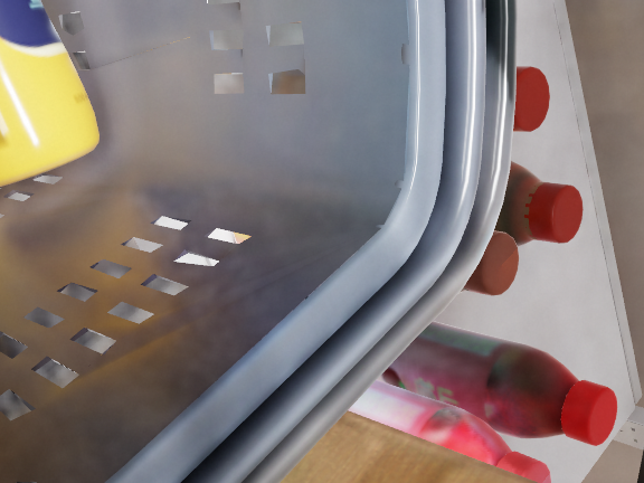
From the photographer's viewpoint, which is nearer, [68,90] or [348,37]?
[348,37]

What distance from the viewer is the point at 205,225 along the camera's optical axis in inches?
12.85

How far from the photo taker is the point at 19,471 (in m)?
0.23

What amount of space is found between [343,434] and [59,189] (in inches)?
7.36

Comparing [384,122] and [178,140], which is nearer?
[384,122]

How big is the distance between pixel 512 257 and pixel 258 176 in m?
0.17

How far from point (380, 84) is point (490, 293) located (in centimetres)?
17.5

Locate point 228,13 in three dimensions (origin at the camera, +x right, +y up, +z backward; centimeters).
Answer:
(-3.9, 9.5, -34.0)

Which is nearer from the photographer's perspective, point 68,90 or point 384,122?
point 384,122

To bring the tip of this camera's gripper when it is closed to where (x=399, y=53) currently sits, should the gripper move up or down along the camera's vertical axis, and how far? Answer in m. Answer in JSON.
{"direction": "up", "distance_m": 0.101}

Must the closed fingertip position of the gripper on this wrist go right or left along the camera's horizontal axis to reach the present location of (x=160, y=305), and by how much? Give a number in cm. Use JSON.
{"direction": "left", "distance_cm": 6.0}

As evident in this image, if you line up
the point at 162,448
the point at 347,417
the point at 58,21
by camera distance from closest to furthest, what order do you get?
the point at 162,448, the point at 347,417, the point at 58,21

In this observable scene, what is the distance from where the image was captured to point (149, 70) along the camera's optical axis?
15.05 inches

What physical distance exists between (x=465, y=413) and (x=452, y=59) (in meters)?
0.30

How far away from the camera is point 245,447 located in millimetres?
239

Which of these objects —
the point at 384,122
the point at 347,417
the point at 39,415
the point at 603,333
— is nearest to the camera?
the point at 39,415

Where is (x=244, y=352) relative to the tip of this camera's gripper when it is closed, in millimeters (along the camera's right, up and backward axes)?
(-27, 1, -136)

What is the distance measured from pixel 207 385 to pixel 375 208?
0.09 meters

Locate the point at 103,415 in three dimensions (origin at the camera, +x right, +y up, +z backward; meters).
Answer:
(-0.066, -0.052, -0.244)

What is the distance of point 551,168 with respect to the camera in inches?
32.65

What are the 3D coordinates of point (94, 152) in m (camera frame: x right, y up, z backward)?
(-0.115, 0.045, -0.412)

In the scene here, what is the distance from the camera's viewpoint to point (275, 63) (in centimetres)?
32.7

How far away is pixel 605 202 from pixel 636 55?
0.19 m

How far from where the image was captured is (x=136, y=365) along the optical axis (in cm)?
26.0

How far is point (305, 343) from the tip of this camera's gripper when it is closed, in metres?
0.15

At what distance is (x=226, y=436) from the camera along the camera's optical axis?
242mm

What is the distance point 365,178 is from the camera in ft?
0.99
